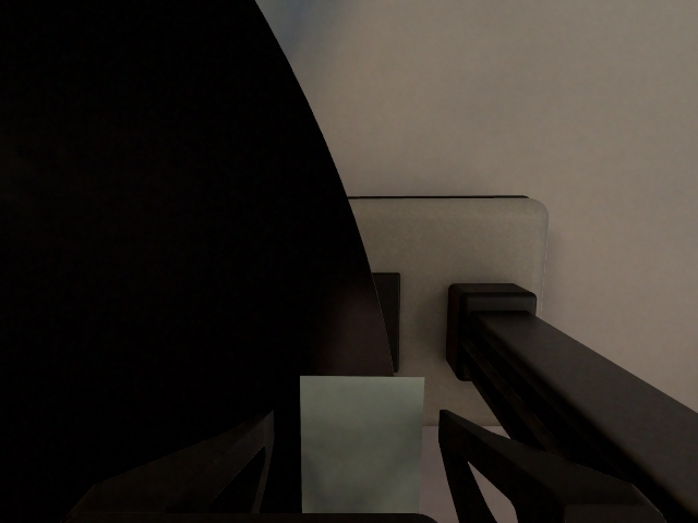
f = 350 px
Question: Would you say pixel (368, 281) lies more than 5.7 cm from where the camera is? Reply YES or NO.
Answer: YES

Question: Find which of pixel (472, 340) and pixel (278, 404) lies farther from the camera.
Answer: pixel (472, 340)

Question: What is the distance between the camera and pixel (98, 351)?
Answer: 14.1 cm

